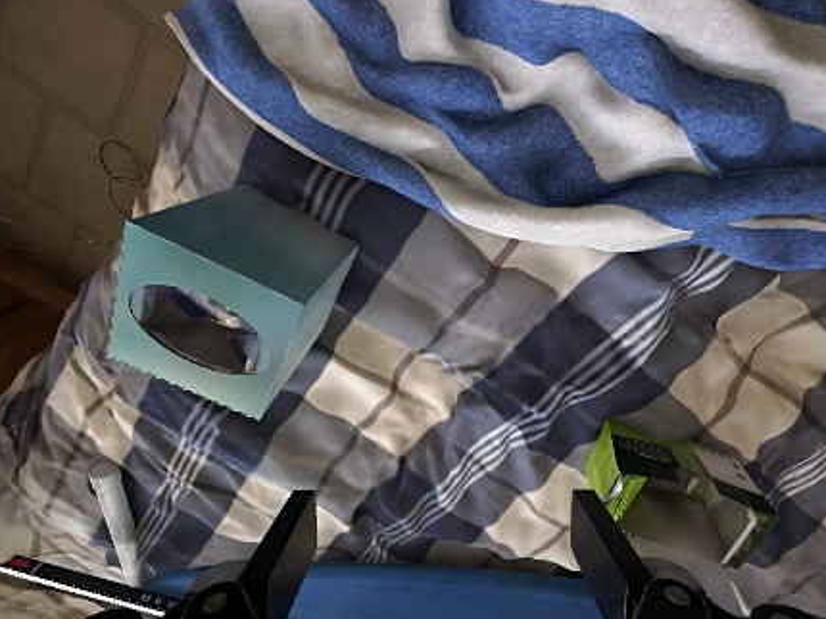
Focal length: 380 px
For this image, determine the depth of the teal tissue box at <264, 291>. 23.3 cm
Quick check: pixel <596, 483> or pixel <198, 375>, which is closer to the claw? Pixel <198, 375>
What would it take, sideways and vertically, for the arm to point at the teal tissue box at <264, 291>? 10.9 cm to the left / 6.4 cm up
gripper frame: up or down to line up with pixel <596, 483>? Down
